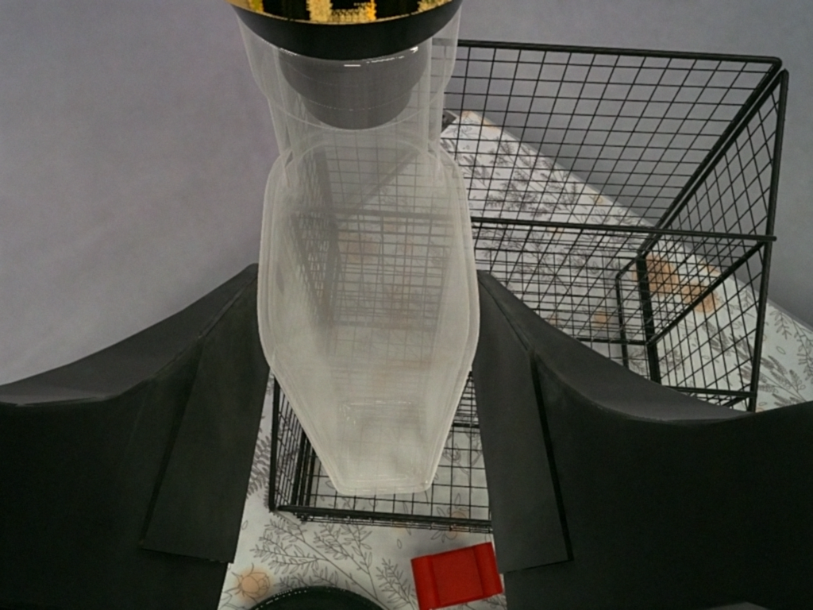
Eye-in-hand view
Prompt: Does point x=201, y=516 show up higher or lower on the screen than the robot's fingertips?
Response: lower

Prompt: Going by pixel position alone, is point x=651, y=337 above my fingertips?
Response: no

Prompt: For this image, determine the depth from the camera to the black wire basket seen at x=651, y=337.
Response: 44.1 cm

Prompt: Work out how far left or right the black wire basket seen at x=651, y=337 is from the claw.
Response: 19.2 cm to the right

